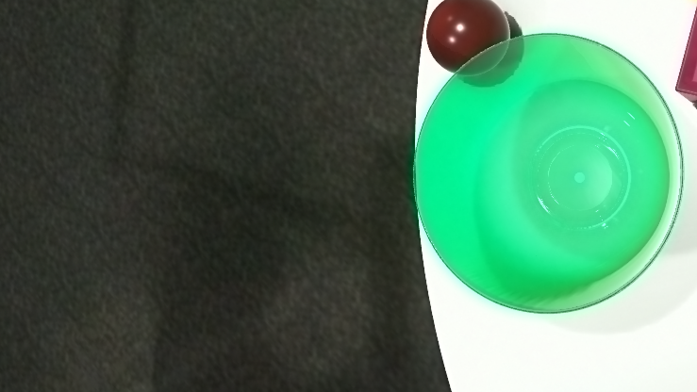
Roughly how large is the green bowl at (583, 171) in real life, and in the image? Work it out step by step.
Physical size ~ 15.3 cm
Edges: (548, 32), (548, 313)
Size in the image = 313 - 32 = 281 px
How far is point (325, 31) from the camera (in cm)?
152.9
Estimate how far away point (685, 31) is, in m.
0.589
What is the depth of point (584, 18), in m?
0.612
